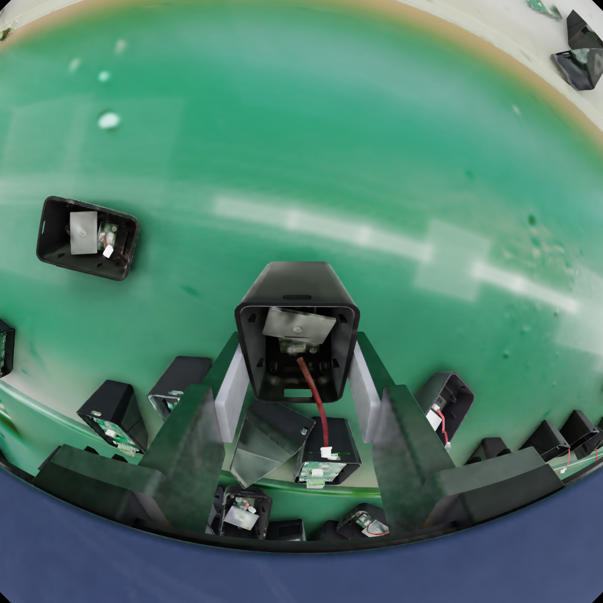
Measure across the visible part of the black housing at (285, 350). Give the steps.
Real size ≈ 4.4 cm
Opposite edges: (238, 340), (349, 365)
Size in pixels = √((349 - 238)² + (365 - 340)²) = 114 px
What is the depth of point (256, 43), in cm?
12.8
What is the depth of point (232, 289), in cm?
17.3
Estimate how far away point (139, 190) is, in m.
0.15
